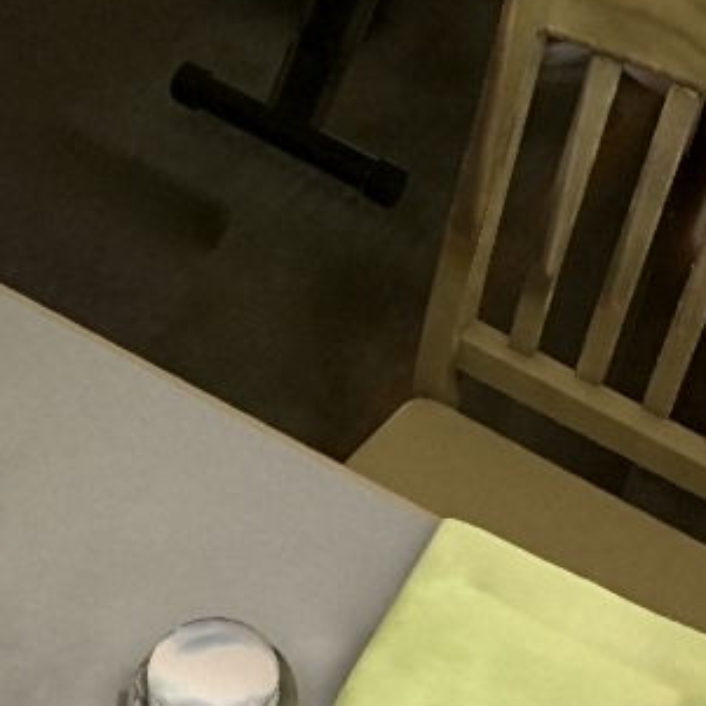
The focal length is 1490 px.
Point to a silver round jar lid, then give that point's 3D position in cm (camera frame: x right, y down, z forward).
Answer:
(231, 664), at (-5.8, 14.7, 70.1)

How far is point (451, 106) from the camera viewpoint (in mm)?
2315

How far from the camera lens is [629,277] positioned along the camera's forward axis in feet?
3.810

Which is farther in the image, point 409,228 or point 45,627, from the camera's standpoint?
point 409,228

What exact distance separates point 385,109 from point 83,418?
1494 mm

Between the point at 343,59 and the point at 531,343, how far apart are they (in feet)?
3.073

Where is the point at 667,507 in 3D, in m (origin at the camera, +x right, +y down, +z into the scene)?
(0.389, 0.191, 1.816)

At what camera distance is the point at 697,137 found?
1.333 m

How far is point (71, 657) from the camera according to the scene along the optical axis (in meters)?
0.767

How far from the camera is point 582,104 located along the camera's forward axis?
3.639ft

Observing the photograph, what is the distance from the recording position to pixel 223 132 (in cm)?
223.0

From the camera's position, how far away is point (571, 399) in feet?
4.047

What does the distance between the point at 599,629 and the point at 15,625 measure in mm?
302

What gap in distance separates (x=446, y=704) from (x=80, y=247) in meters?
1.414

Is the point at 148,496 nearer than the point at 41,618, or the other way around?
the point at 41,618

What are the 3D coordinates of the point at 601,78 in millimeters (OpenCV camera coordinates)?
(181, -199, 1092)

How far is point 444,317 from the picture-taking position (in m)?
1.253
